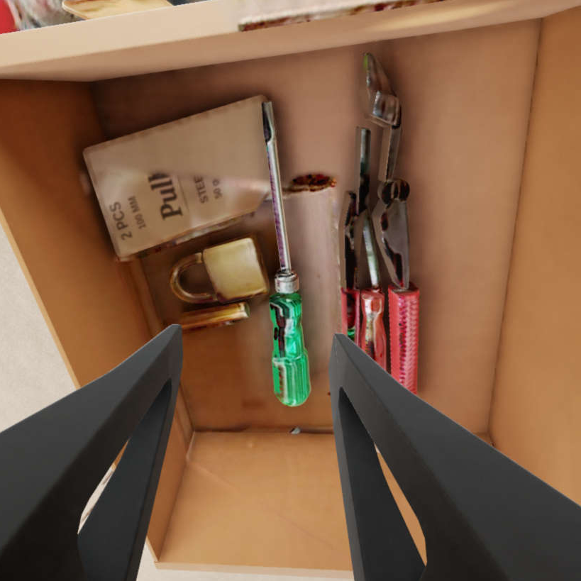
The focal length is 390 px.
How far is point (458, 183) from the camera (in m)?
0.20
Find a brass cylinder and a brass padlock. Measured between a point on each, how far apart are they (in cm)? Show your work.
Brass cylinder: at (235, 311), depth ≈ 23.6 cm
Brass padlock: at (237, 260), depth ≈ 21.8 cm
Gap across the image ≈ 3.1 cm
Depth gap = 23.6 - 21.8 = 1.8 cm
Total distance = √(gap across the image² + depth gap²) = √(3.1² + 1.8²) = 3.6 cm
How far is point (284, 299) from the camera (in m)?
0.23
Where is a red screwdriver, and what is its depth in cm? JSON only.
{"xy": [371, 315], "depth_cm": 22.4}
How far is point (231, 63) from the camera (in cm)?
18.8
